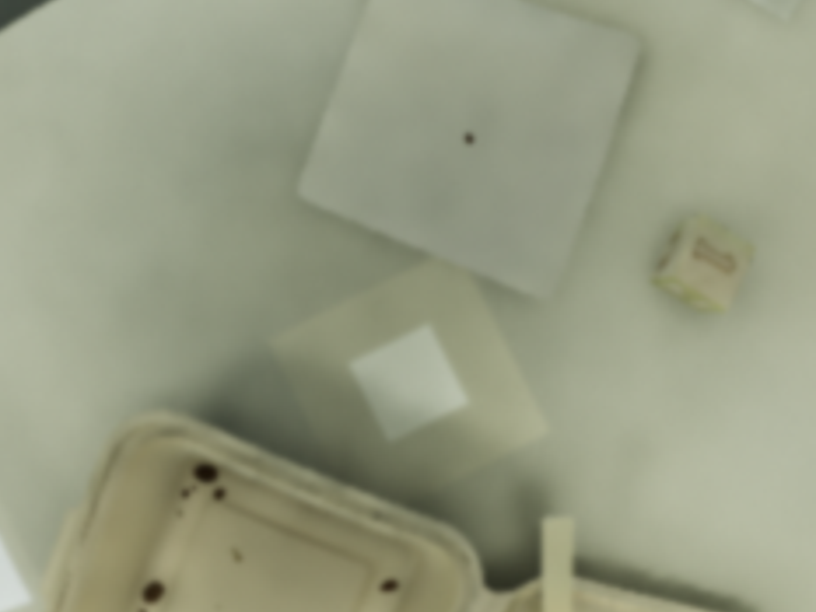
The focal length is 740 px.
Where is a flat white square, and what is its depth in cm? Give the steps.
Location: (436, 162)
Edges: (339, 74), (598, 171)
Size in the image = sqrt((598 - 339)^2 + (171 - 74)^2) = 277 px
Real size ≈ 12.1 cm
Depth = focal length * real size / size in the image = 740 * 12.1 / 277 = 32.3 cm
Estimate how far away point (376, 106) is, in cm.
31.9
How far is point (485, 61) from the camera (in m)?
0.320
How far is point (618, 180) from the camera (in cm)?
31.6
